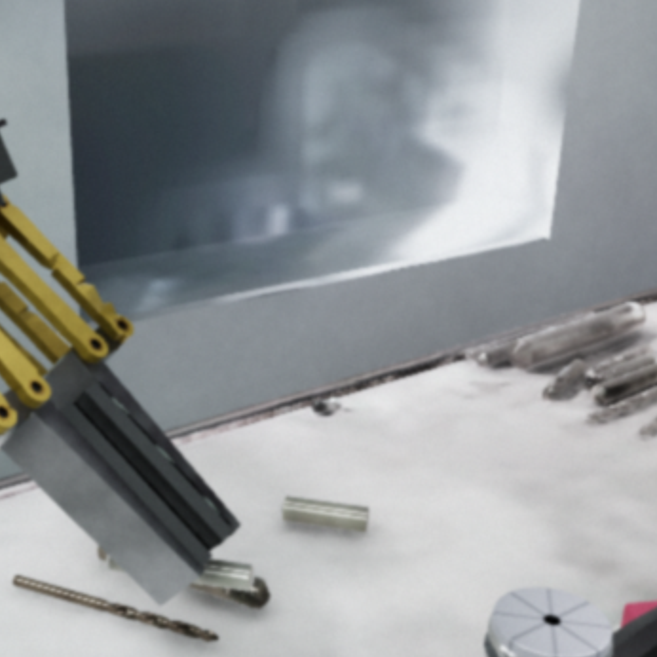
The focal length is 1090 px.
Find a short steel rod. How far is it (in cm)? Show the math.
Position in the image: (327, 511)
Endpoints: (281, 508), (368, 519)
Apparent size = sqrt((368 - 281)**2 + (519 - 508)**2) = 88 px
Physical size ~ 3.6 cm
Distance = focal length * physical size / apparent size = 1090 * 3.6 / 88 = 44.6 cm
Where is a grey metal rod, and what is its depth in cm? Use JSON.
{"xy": [640, 397], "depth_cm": 55.2}
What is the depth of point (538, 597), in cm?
27.5
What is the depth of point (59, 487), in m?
0.34
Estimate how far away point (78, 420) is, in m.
0.34
